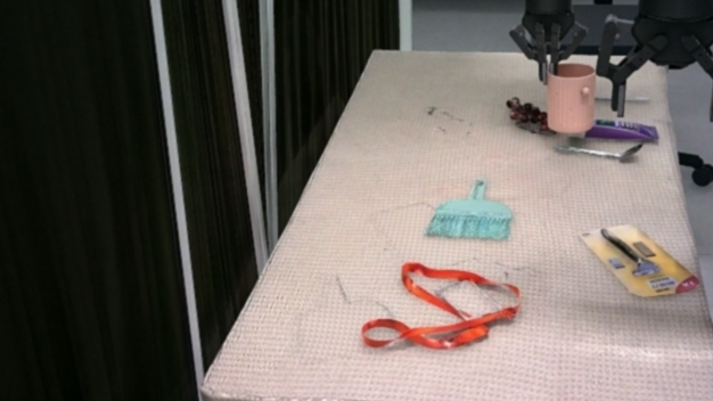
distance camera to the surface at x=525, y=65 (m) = 2.04
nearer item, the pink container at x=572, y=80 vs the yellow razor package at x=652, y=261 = yellow razor package
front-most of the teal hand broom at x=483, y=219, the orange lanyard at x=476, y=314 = orange lanyard
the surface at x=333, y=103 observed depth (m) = 2.37
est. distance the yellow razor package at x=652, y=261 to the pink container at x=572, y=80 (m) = 0.38
